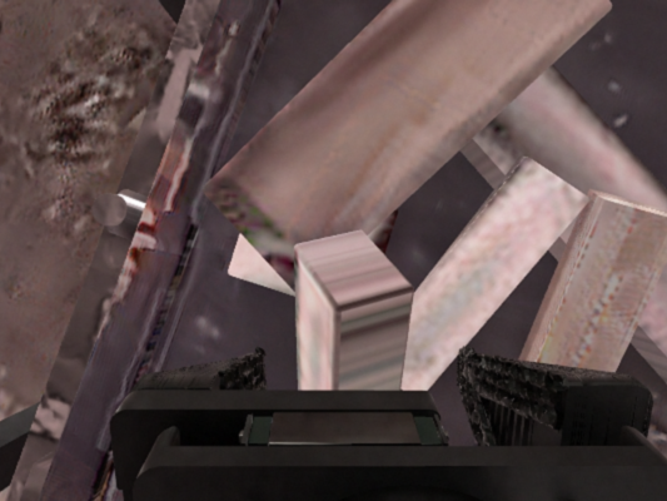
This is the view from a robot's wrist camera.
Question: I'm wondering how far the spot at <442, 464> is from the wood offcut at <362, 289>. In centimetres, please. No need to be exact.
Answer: 8

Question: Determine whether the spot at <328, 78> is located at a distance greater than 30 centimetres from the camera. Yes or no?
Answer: no

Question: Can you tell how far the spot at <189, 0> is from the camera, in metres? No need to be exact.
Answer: 0.35

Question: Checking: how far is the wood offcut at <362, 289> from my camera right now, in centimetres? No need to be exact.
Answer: 17

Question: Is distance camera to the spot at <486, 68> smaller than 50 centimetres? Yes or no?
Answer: yes

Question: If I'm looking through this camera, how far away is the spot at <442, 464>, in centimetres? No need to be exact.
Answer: 9

